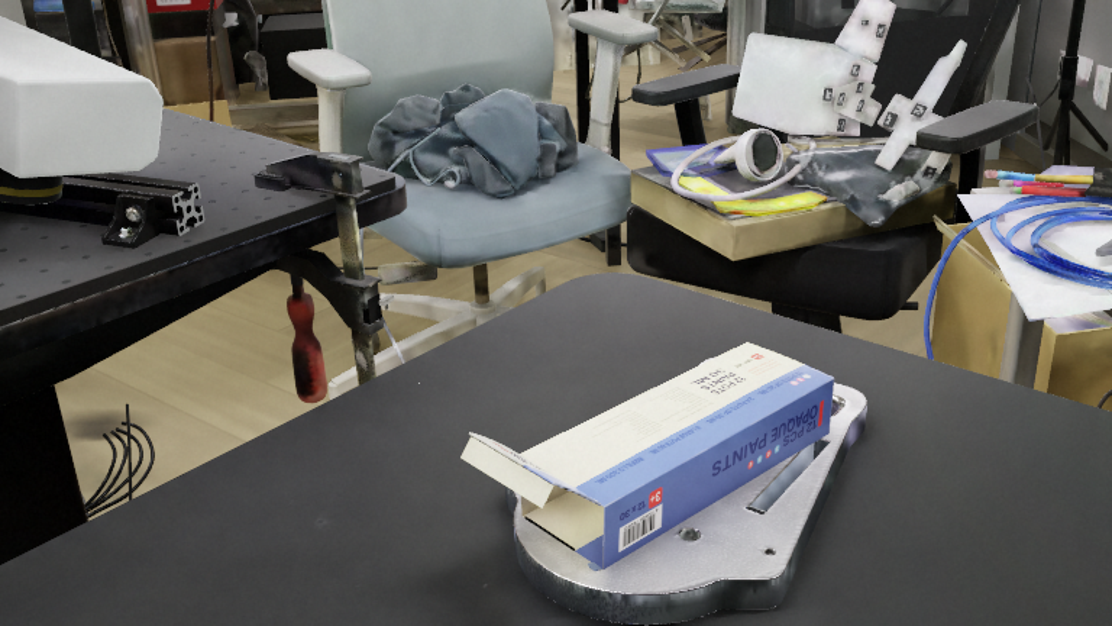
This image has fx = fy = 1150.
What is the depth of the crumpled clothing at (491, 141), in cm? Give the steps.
Real span ≈ 37.9 cm
Edges: (377, 122), (578, 156)
Apparent span = √((578 − 377)² + (156 − 122)²) = 204 px
Depth = focal length × real span / apparent span = 1150 × 37.9 / 204 = 213.7 cm
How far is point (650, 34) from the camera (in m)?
2.120
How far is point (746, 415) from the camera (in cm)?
69.5
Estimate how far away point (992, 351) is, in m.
1.675
